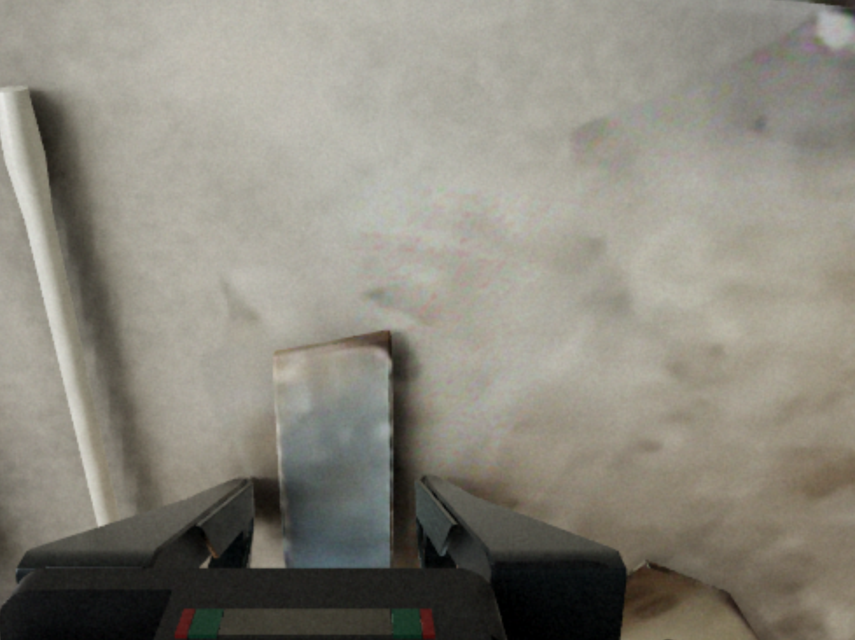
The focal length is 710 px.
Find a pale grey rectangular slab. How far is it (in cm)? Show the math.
Location: (338, 511)
Edges: (278, 452), (393, 449)
Apparent size = sqrt((393 - 278)^2 + (452 - 449)^2) = 115 px
True size: about 2.8 cm
Distance from the camera = focal length * true size / apparent size = 710 * 2.8 / 115 = 17.3 cm
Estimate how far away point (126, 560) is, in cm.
10.8
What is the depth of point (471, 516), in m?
0.132
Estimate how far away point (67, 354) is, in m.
0.156
